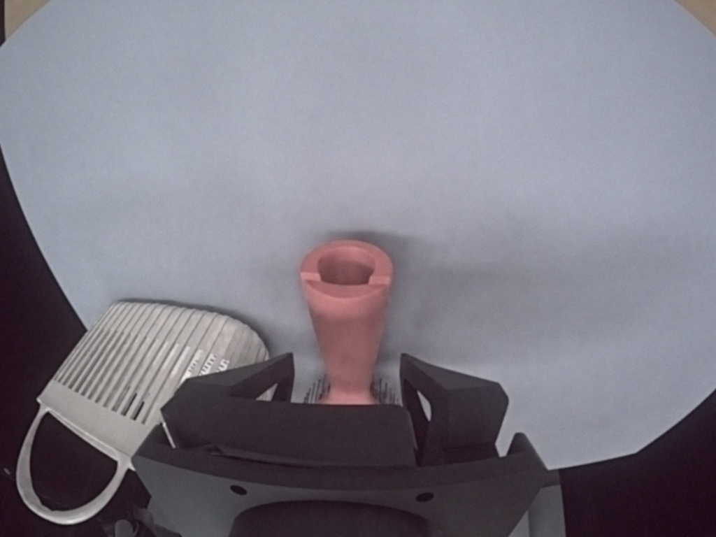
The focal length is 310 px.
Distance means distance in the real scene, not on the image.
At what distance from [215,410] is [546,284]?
0.150 metres

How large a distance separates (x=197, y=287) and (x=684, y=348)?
381 mm

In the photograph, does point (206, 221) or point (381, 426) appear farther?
point (206, 221)

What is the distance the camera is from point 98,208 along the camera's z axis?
0.139m

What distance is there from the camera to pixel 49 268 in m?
0.776

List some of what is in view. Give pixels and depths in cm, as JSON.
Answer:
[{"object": "white slotted basket", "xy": [183, 335], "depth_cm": 15.3}, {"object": "pink hairbrush", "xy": [342, 296], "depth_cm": 10.0}]

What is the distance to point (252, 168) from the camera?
0.386 ft

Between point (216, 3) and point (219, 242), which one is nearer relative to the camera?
point (216, 3)

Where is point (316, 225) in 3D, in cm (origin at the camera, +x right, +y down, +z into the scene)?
(-1.8, -1.8, 13.1)

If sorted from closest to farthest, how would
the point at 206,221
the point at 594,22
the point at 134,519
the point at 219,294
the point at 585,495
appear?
1. the point at 594,22
2. the point at 206,221
3. the point at 219,294
4. the point at 134,519
5. the point at 585,495

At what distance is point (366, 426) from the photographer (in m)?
0.069

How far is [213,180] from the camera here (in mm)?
122

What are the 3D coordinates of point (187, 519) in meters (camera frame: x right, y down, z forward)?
(-0.048, 0.071, 0.058)

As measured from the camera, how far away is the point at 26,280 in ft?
2.178

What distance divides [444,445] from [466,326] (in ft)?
0.281

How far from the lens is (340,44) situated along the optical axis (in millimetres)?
85

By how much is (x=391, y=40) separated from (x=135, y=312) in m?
0.208

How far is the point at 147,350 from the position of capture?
14.3cm
